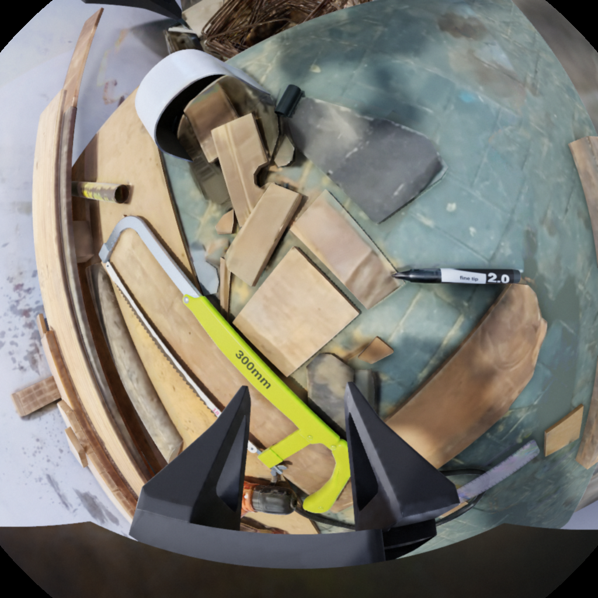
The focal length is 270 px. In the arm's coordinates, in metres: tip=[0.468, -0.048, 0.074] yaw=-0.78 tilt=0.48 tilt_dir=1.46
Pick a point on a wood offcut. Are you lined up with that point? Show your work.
Wood offcut: at (259, 226)
Where the gripper would land: (335, 330)
Error right in the picture ≈ -0.069 m
Error up in the picture ≈ 0.089 m
Picture right, in the arm's axes = (cos(yaw), sin(yaw)) = (cos(-0.78), sin(-0.78)) = (0.711, -0.703)
Picture up, in the arm's axes = (-sin(yaw), cos(yaw)) = (0.703, 0.711)
Move = error right × picture right + error up × picture up = -0.069 × (0.711, -0.703) + 0.089 × (0.703, 0.711) = (0.014, 0.112) m
New position = tip + move = (0.468, -0.048) + (0.014, 0.112) = (0.482, 0.064) m
Length of the move = √(0.014² + 0.112²) = 0.113 m
Lined up (within 0.02 m)? 0.113 ≥ 0.02, so no
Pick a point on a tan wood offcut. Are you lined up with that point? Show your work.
Tan wood offcut: at (289, 294)
Where the gripper would land: (335, 330)
Error right in the picture ≈ -0.042 m
Error up in the picture ≈ 0.029 m
Picture right, in the arm's axes = (cos(yaw), sin(yaw)) = (cos(-0.78), sin(-0.78)) = (0.711, -0.703)
Picture up, in the arm's axes = (-sin(yaw), cos(yaw)) = (0.703, 0.711)
Move = error right × picture right + error up × picture up = -0.042 × (0.711, -0.703) + 0.029 × (0.703, 0.711) = (-0.009, 0.050) m
New position = tip + move = (0.468, -0.048) + (-0.009, 0.050) = (0.459, 0.002) m
Length of the move = √((-0.009)² + 0.050²) = 0.051 m
Lined up (within 0.02 m)? 0.051 ≥ 0.02, so no
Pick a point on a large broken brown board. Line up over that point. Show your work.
Large broken brown board: at (471, 399)
Where the gripper would land: (335, 330)
Error right in the picture ≈ 0.136 m
Error up in the picture ≈ -0.059 m
Picture right, in the arm's axes = (cos(yaw), sin(yaw)) = (cos(-0.78), sin(-0.78)) = (0.711, -0.703)
Picture up, in the arm's axes = (-sin(yaw), cos(yaw)) = (0.703, 0.711)
Move = error right × picture right + error up × picture up = 0.136 × (0.711, -0.703) + (-0.059) × (0.703, 0.711) = (0.055, -0.138) m
New position = tip + move = (0.468, -0.048) + (0.055, -0.138) = (0.523, -0.186) m
Length of the move = √(0.055² + (-0.138)²) = 0.149 m
Lined up before moving (within 0.02 m)? 0.149 ≥ 0.02, so no
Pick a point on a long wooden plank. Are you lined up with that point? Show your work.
Long wooden plank: at (66, 243)
Where the gripper would land: (335, 330)
Error right in the picture ≈ -0.347 m
Error up in the picture ≈ 0.094 m
Picture right, in the arm's axes = (cos(yaw), sin(yaw)) = (cos(-0.78), sin(-0.78)) = (0.711, -0.703)
Picture up, in the arm's axes = (-sin(yaw), cos(yaw)) = (0.703, 0.711)
Move = error right × picture right + error up × picture up = -0.347 × (0.711, -0.703) + 0.094 × (0.703, 0.711) = (-0.181, 0.311) m
New position = tip + move = (0.468, -0.048) + (-0.181, 0.311) = (0.287, 0.263) m
Length of the move = √((-0.181)² + 0.311²) = 0.360 m
Lined up (within 0.02 m)? 0.360 ≥ 0.02, so no
